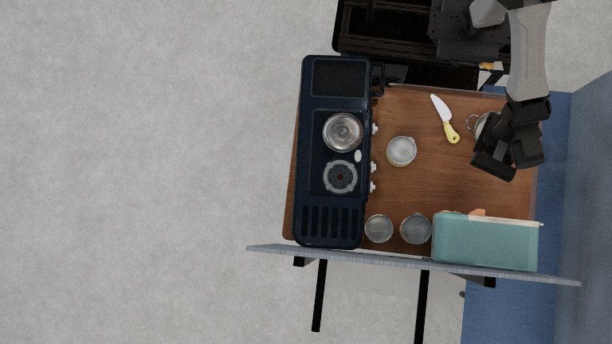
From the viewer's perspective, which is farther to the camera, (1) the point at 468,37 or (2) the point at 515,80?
(1) the point at 468,37

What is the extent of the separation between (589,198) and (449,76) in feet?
2.314

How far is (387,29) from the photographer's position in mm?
1552

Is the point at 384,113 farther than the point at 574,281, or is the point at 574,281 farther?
the point at 384,113

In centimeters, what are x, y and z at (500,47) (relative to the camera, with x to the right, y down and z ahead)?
(48.2, -31.0, 146.6)

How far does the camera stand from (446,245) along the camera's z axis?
1248mm

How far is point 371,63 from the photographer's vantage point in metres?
1.414

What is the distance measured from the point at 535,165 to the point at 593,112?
1.436 ft

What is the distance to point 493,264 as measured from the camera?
123.9cm

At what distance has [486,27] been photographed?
1.299 metres

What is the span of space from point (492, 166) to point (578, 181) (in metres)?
0.465

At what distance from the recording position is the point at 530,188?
1.389 m

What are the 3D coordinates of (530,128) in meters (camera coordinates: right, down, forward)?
(0.439, -0.085, 1.155)

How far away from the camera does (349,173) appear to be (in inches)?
54.56

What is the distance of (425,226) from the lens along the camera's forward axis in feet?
4.352

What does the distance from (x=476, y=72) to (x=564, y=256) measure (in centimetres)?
73.1

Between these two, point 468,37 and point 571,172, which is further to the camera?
point 571,172
